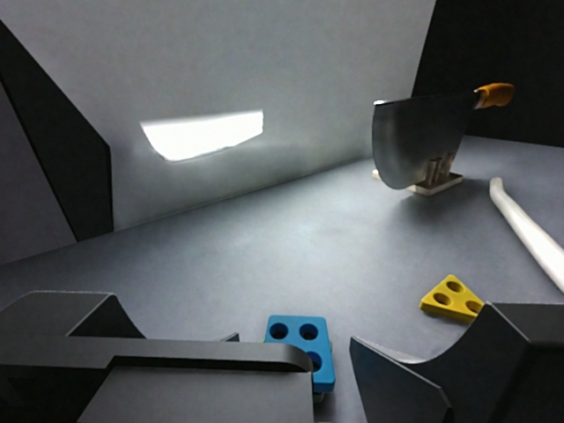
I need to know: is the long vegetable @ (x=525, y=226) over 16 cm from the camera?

yes

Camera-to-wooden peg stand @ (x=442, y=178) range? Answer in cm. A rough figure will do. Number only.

42

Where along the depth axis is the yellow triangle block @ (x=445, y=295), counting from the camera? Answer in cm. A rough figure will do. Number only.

20

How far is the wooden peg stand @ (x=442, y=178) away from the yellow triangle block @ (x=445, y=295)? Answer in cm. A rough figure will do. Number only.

29

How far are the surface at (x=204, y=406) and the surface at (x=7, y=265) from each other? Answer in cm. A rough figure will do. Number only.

35

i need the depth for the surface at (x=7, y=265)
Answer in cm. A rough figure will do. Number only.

26

